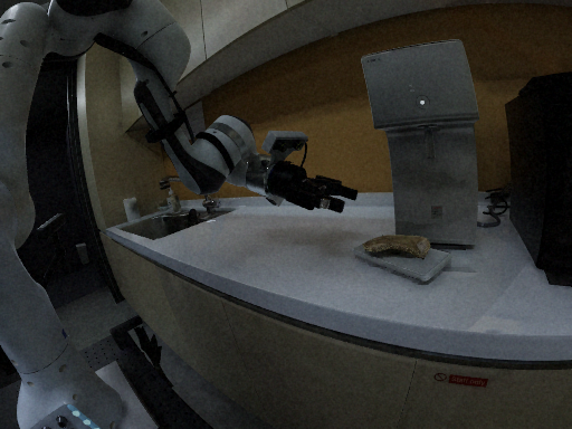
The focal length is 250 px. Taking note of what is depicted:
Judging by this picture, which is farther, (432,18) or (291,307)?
(432,18)

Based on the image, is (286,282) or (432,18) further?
(432,18)

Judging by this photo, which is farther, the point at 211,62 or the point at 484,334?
the point at 211,62

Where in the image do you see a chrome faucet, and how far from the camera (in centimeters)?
(208, 203), 132.5 centimeters

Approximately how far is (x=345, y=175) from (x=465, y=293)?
70.7 cm

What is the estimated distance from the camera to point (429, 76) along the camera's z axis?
297 millimetres

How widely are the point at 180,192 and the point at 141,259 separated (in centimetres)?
89.0

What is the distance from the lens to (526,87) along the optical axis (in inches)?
9.50

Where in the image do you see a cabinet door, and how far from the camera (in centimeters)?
(326, 374), 43.4 centimeters

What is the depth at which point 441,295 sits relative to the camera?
1.017 feet

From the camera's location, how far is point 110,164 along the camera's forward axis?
1.480 metres

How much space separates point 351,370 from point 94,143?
1978mm

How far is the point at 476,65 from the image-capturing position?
51.9 cm

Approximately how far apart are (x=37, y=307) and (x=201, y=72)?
41.87 inches

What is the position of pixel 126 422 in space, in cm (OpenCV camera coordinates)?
(-24.1, 31.6, 22.1)

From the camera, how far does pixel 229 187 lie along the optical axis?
140.1cm

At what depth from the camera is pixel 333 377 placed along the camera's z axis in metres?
0.424

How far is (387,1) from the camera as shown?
515mm

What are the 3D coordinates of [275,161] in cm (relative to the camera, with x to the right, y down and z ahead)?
(-2.2, -10.8, 49.2)
